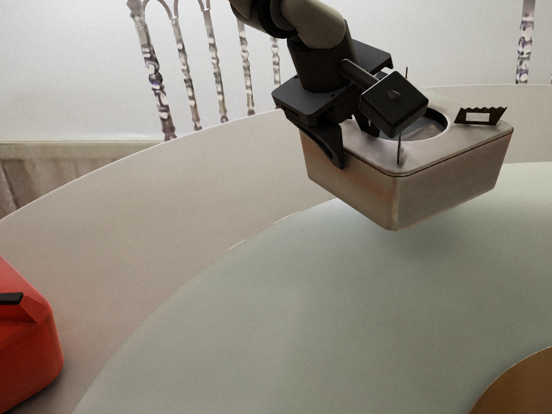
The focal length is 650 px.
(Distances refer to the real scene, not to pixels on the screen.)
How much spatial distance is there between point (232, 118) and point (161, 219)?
4.141 feet

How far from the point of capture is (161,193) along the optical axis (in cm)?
82.8

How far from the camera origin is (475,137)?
65.0cm

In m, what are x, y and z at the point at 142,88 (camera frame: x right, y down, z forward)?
(-0.466, -0.412, 2.256)

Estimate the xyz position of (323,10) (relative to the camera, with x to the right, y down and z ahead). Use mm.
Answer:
(38, -159, 525)

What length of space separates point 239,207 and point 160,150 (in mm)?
203

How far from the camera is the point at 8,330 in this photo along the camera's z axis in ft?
1.73

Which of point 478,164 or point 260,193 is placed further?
point 260,193

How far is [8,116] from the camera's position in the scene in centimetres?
212.5

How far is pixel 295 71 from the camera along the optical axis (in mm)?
2300

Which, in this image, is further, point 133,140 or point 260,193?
point 133,140

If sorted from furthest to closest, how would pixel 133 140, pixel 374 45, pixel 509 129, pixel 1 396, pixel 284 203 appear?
pixel 374 45 → pixel 133 140 → pixel 284 203 → pixel 509 129 → pixel 1 396

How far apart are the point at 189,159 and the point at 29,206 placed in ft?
0.71

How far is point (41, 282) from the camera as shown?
27.15 inches

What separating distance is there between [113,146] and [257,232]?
129.6cm

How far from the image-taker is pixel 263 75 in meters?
2.29

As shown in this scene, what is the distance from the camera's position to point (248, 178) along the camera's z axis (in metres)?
0.85
